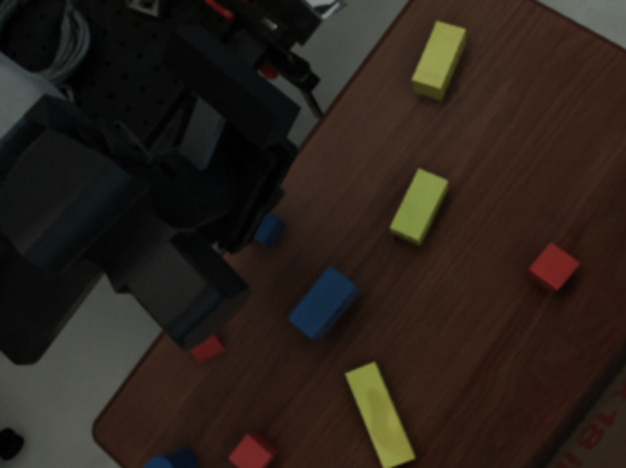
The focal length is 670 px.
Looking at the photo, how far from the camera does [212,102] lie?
0.413 m

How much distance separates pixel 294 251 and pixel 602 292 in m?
0.275

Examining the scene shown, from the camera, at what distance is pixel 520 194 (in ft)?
2.036

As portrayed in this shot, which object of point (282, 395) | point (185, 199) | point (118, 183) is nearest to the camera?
point (118, 183)

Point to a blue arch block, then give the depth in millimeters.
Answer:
(305,319), 576 millimeters

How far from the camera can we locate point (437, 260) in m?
0.623

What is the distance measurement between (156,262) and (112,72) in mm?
388

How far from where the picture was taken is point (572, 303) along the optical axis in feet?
1.954

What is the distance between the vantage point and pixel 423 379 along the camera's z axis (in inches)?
23.85

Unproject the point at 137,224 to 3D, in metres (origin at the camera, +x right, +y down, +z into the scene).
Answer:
(-0.099, -0.005, 0.371)

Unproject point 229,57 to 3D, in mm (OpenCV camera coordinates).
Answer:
(-52, -108, 415)

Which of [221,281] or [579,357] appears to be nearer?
[221,281]

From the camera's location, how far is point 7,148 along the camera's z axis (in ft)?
1.099

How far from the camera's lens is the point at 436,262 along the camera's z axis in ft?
2.044

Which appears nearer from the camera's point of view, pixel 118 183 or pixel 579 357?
pixel 118 183

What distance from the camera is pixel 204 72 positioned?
0.408 meters

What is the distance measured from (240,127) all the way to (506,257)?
1.019ft

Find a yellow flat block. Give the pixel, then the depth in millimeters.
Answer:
(370,384), 598 millimeters

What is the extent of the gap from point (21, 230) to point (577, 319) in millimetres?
466
